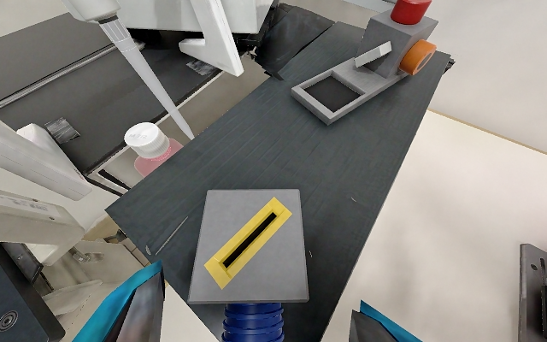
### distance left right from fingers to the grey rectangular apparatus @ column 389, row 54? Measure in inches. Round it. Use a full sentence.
Seen from the wrist camera, the grey rectangular apparatus @ column 389, row 54 is offset from the fingertips by 7 in right.

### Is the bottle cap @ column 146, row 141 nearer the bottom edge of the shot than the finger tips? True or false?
False.

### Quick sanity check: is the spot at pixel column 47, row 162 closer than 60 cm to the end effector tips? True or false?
True

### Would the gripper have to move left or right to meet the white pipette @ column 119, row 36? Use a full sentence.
The side of the gripper that the white pipette @ column 119, row 36 is on is the left.

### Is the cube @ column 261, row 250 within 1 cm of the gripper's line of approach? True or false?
False

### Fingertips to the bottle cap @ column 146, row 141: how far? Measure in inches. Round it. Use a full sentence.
The gap between the jaw tips and the bottle cap @ column 146, row 141 is about 9 in.

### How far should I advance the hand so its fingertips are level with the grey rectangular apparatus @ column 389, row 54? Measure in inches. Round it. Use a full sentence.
Moving straight along its axis, the tool tip reaches the level of the grey rectangular apparatus @ column 389, row 54 after 9 in.

